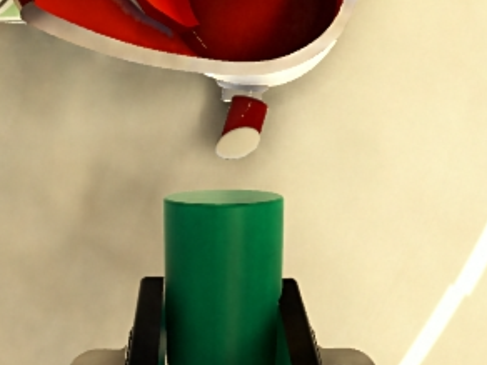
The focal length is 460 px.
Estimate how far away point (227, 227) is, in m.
0.100
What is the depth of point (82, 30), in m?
0.096
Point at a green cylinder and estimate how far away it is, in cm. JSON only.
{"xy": [229, 225], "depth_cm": 10.0}
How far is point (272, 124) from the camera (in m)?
0.187
